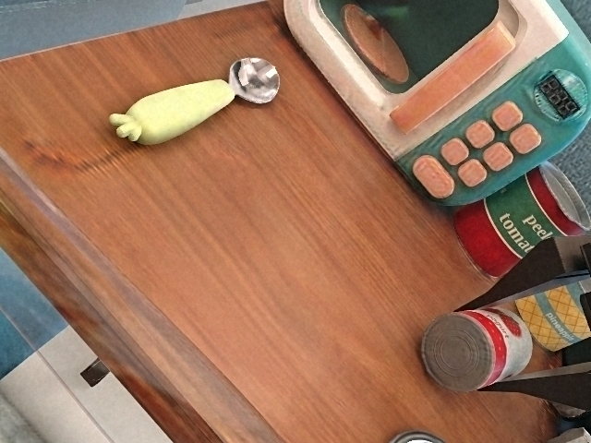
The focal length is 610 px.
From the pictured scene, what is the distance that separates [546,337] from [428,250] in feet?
0.436

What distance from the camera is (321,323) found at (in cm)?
32.3

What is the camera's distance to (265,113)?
0.392m

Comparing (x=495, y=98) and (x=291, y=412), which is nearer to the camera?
(x=291, y=412)

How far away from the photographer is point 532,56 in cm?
41.2

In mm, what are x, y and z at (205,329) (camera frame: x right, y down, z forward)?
(-39, 47, 266)

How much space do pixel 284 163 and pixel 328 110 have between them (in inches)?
3.80

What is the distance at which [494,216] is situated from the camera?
0.478 metres

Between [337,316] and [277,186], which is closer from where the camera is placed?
[337,316]

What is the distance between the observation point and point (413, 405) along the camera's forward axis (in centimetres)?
34.1

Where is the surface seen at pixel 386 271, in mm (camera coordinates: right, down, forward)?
(58, 32, 395)

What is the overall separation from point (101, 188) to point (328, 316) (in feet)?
0.448

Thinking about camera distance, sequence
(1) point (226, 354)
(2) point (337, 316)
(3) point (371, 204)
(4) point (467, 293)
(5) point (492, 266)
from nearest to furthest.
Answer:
(1) point (226, 354)
(2) point (337, 316)
(3) point (371, 204)
(4) point (467, 293)
(5) point (492, 266)

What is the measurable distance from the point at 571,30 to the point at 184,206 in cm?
30.0

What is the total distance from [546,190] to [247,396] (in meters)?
0.296

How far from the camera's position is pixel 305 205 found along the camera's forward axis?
14.55 inches

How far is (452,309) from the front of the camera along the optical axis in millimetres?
430

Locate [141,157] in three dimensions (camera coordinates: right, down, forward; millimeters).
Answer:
(-73, -31, 294)

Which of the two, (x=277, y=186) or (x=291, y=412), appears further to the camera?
(x=277, y=186)

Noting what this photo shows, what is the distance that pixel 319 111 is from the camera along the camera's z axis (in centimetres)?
44.5

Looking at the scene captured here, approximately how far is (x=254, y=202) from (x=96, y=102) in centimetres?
9.6

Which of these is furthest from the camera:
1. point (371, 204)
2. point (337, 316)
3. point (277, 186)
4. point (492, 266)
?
point (492, 266)

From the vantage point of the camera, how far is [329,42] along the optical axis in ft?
1.514
